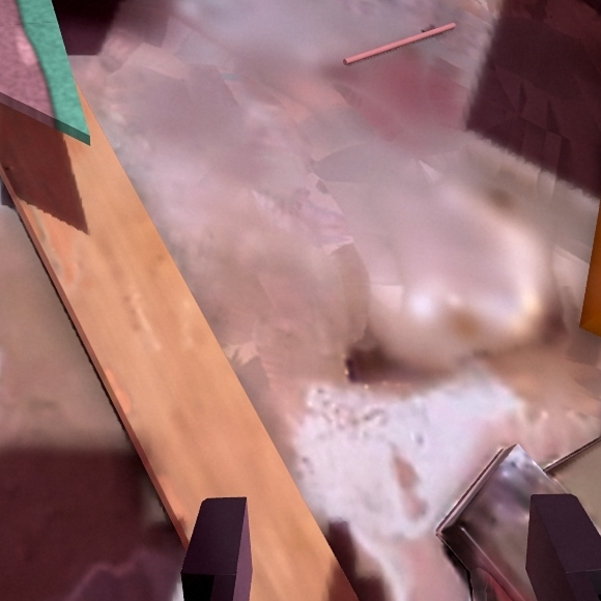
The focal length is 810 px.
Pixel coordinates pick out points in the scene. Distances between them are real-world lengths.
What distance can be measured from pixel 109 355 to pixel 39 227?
0.159 feet

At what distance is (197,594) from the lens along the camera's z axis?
0.377 ft

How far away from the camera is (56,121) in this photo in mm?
194

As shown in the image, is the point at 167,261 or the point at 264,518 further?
the point at 167,261

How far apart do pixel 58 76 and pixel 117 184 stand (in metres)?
0.075

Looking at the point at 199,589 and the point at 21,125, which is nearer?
the point at 199,589

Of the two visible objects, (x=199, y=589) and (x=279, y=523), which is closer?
(x=199, y=589)

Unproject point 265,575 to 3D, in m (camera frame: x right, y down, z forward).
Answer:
(-0.010, 0.078, 0.226)

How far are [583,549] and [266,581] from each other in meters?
0.128

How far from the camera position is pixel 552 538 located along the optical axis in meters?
0.119

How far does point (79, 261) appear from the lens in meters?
0.255

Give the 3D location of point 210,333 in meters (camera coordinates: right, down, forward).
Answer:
(-0.029, 0.010, 0.257)

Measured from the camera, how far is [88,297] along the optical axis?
0.820 feet

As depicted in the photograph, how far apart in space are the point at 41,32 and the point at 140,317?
0.088 m

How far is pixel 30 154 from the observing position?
0.268 meters

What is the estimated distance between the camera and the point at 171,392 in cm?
24.4

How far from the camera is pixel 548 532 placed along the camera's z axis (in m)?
0.120
